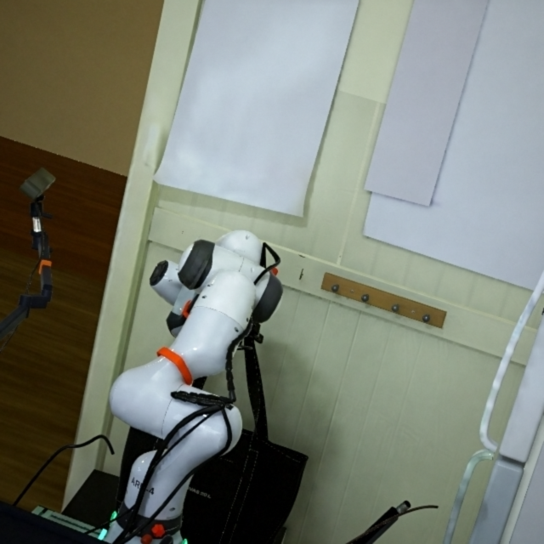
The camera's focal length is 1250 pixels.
Which is closest to the camera between point column 155, row 392 and the large paper sheet near column 221, row 146?
Options: point column 155, row 392 | the large paper sheet near column 221, row 146
point column 155, row 392
Find the distance between point column 432, row 181 and the large paper sheet near column 221, row 146.
Options: 0.36 meters | 0.79 meters | 0.53 meters
0.53 meters
Can you tell how far point column 464, row 304 is from the camera?
Options: 1.74 meters | 5.40 meters | 3.07 meters | 9.50 meters
3.07 meters
Camera distance of point column 445, row 134?
Options: 9.12 meters | 1.70 meters | 5.20 meters | 2.97 meters
2.97 meters
What's the range from the camera to point column 418, row 164?
Options: 3.01 meters | 11.83 meters | 23.46 meters | 5.96 meters
3.01 meters
Range to point column 432, row 181?
Options: 9.15 meters | 3.00 meters | 5.24 meters | 1.72 meters
3.00 meters
Estimate depth: point column 514, row 178.
Options: 1.89 meters | 1.21 meters | 2.95 meters
2.95 meters
